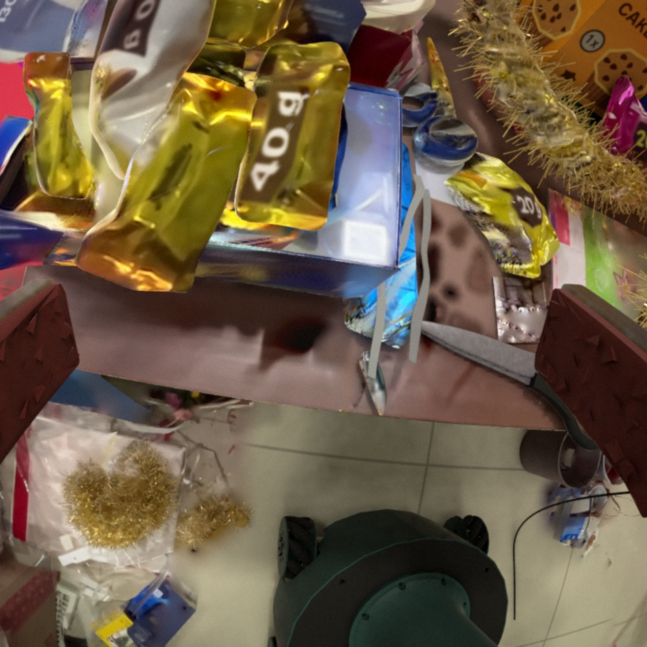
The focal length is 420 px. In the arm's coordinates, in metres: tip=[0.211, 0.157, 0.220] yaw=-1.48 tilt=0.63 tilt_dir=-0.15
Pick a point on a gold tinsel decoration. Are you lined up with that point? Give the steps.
Gold tinsel decoration: at (565, 128)
Going straight down, the gripper lands at: (256, 368)
Gap right in the image ~ 0.167 m
Gap up in the image ~ 0.135 m
Image right, in the arm's axes = (cos(yaw), sin(yaw)) = (cos(-1.48), sin(-1.48)) = (0.091, -0.996)
Image up, in the arm's axes = (-sin(yaw), cos(yaw)) = (0.996, 0.091)
Move = gap right * image right + gap up * image up = 0.167 * (0.091, -0.996) + 0.135 * (0.996, 0.091) = (0.150, -0.154) m
New position = tip + move = (0.211, 0.157) + (0.150, -0.154) = (0.361, 0.003) m
Distance to move = sqrt(0.150**2 + (-0.154)**2) = 0.215 m
Lined up (within 0.02 m)? 0.215 >= 0.02, so no
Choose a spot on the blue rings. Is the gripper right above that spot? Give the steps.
Blue rings: at (433, 149)
Going straight down, the gripper lands at: (256, 368)
Gap right in the image ~ 0.104 m
Gap up in the image ~ 0.136 m
Image right, in the arm's axes = (cos(yaw), sin(yaw)) = (cos(-1.48), sin(-1.48)) = (0.091, -0.996)
Image up, in the arm's axes = (-sin(yaw), cos(yaw)) = (0.996, 0.091)
Move = gap right * image right + gap up * image up = 0.104 * (0.091, -0.996) + 0.136 * (0.996, 0.091) = (0.145, -0.091) m
New position = tip + move = (0.211, 0.157) + (0.145, -0.091) = (0.356, 0.066) m
Distance to move = sqrt(0.145**2 + (-0.091)**2) = 0.171 m
Lined up (within 0.02 m)? 0.171 >= 0.02, so no
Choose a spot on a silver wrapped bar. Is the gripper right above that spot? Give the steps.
Silver wrapped bar: at (135, 60)
Going straight down, the gripper lands at: (256, 368)
Gap right in the image ~ -0.051 m
Gap up in the image ~ 0.092 m
Image right, in the arm's axes = (cos(yaw), sin(yaw)) = (cos(-1.48), sin(-1.48)) = (0.091, -0.996)
Image up, in the arm's axes = (-sin(yaw), cos(yaw)) = (0.996, 0.091)
Move = gap right * image right + gap up * image up = -0.051 * (0.091, -0.996) + 0.092 * (0.996, 0.091) = (0.087, 0.059) m
New position = tip + move = (0.211, 0.157) + (0.087, 0.059) = (0.298, 0.216) m
Distance to move = sqrt(0.087**2 + 0.059**2) = 0.105 m
Lined up (within 0.02 m)? 0.105 >= 0.02, so no
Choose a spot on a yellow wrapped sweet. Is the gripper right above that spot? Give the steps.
Yellow wrapped sweet: at (511, 213)
Going straight down, the gripper lands at: (256, 368)
Gap right in the image ~ 0.147 m
Gap up in the image ~ 0.093 m
Image right, in the arm's axes = (cos(yaw), sin(yaw)) = (cos(-1.48), sin(-1.48)) = (0.091, -0.996)
Image up, in the arm's axes = (-sin(yaw), cos(yaw)) = (0.996, 0.091)
Move = gap right * image right + gap up * image up = 0.147 * (0.091, -0.996) + 0.093 * (0.996, 0.091) = (0.106, -0.138) m
New position = tip + move = (0.211, 0.157) + (0.106, -0.138) = (0.317, 0.019) m
Distance to move = sqrt(0.106**2 + (-0.138)**2) = 0.174 m
Lined up (within 0.02 m)? 0.174 >= 0.02, so no
